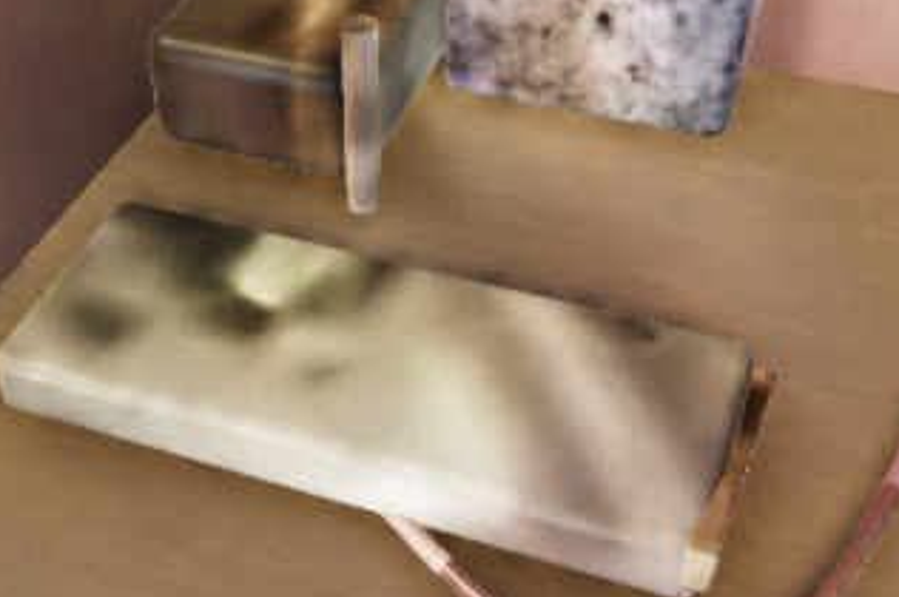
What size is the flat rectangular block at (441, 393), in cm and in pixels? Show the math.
Actual size ≈ 13.0 cm
Edge pixels: (54, 281), (742, 480)
Size in pixels = √((742 − 54)² + (480 − 281)²) = 716 px
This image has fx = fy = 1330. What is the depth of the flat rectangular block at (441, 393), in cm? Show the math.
Depth = focal length × actual size ÷ size in pixels = 1330 × 13.0 ÷ 716 = 24.1 cm
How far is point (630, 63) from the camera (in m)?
0.298
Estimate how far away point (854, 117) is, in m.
0.311
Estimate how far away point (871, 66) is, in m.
0.316
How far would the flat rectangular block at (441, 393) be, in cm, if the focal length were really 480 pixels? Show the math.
Depth = focal length × actual size ÷ size in pixels = 480 × 13.0 ÷ 716 = 8.7 cm
